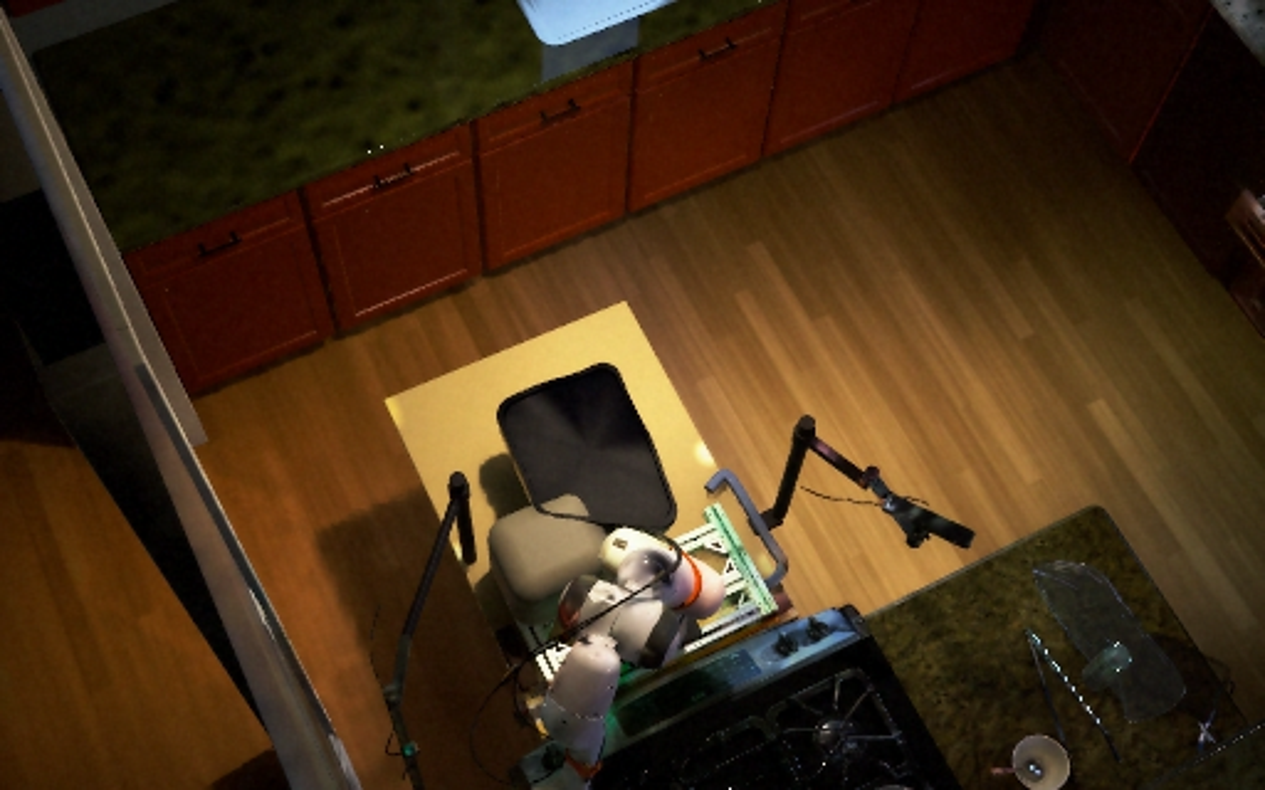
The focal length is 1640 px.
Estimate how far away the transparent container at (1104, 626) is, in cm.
328.9
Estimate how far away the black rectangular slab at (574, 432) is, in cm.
358.1
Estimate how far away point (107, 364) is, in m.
2.289
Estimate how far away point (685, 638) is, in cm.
344.8
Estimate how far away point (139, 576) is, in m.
4.365
